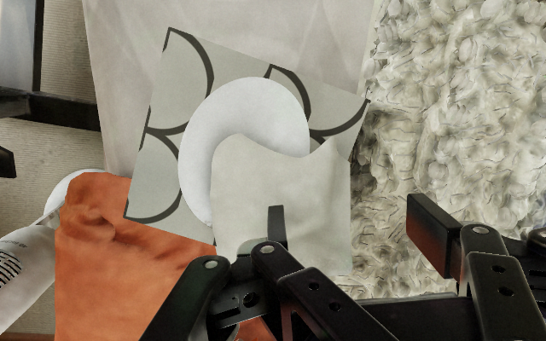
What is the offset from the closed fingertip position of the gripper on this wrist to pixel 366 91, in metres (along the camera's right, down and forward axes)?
(0.024, -0.070, 0.047)

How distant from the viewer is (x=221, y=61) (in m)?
0.179

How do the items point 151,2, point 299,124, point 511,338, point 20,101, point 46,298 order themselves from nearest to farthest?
1. point 511,338
2. point 299,124
3. point 151,2
4. point 20,101
5. point 46,298

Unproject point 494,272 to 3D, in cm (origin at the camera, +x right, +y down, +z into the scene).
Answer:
(5.6, 2.6, 8.7)

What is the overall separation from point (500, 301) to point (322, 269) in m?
0.110

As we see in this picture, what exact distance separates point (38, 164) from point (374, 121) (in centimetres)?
107.1

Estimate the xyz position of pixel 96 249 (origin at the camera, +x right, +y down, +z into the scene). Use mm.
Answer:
(-163, 73, 321)

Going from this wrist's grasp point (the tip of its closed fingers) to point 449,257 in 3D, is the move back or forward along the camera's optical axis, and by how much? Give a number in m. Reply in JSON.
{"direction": "back", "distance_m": 0.040}

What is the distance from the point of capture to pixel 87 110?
83.1cm

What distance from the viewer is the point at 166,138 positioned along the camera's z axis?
0.189 metres

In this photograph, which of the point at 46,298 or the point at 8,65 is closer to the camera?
the point at 8,65

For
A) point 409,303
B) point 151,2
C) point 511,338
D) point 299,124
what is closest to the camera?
point 511,338

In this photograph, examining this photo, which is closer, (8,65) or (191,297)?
(191,297)

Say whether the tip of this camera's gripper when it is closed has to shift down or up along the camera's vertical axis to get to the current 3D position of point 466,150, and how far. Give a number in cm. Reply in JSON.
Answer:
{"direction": "up", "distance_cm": 3.2}

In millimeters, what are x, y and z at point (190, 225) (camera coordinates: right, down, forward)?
(-48, 32, 202)

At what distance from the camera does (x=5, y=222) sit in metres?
1.031

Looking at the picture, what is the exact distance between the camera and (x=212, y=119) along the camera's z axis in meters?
0.190

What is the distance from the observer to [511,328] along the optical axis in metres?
0.070

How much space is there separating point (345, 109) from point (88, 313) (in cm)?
30.3

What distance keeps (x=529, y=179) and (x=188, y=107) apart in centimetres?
19.5

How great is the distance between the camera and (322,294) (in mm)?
85

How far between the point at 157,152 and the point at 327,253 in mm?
107

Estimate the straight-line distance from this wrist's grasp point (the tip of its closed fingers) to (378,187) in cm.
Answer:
5.9

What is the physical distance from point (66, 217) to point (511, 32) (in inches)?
15.70

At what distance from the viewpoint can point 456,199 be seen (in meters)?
0.206

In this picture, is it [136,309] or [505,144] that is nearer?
[505,144]

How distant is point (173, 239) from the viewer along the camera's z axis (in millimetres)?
330
